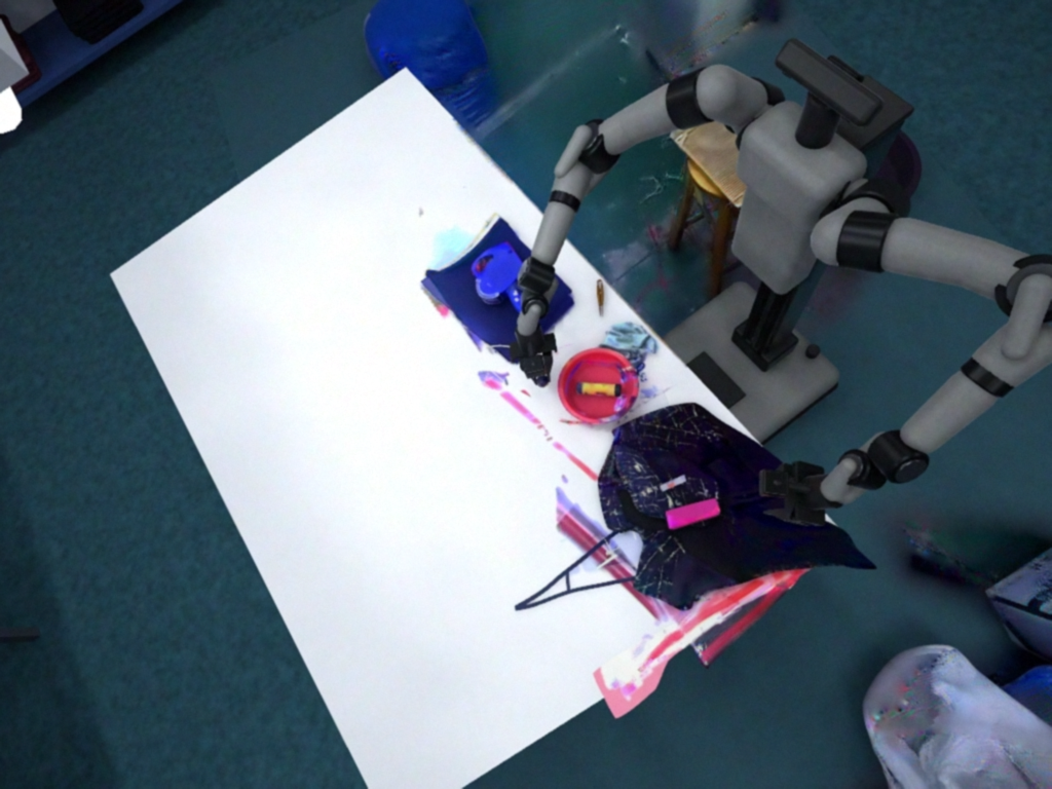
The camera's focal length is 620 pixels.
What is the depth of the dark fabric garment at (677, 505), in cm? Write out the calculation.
Actual span ≈ 40.8 cm
Edges: (656, 410), (697, 596)
Span in the image = √((697 − 656)² + (596 − 410)²) = 190 px
Distance = focal length × actual span ÷ span in the image = 620 × 40.8 ÷ 190 = 133.1 cm
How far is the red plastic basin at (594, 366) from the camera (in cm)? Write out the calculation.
Actual span ≈ 18.3 cm
Edges: (558, 386), (638, 386)
Span in the image = 638 − 558 = 80 px
Distance = focal length × actual span ÷ span in the image = 620 × 18.3 ÷ 80 = 141.8 cm
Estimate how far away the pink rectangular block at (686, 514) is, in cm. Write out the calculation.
Actual span ≈ 10.9 cm
Edges: (667, 520), (718, 505)
Span in the image = √((718 − 667)² + (520 − 505)²) = 53 px
Distance = focal length × actual span ÷ span in the image = 620 × 10.9 ÷ 53 = 127.5 cm
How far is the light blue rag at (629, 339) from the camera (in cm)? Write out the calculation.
Actual span ≈ 11.8 cm
Edges: (608, 332), (655, 349)
Span in the image = √((655 − 608)² + (349 − 332)²) = 50 px
Distance = focal length × actual span ÷ span in the image = 620 × 11.8 ÷ 50 = 146.3 cm
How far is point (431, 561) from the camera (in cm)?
140.3
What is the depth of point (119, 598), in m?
2.344
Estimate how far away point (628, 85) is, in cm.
271.7
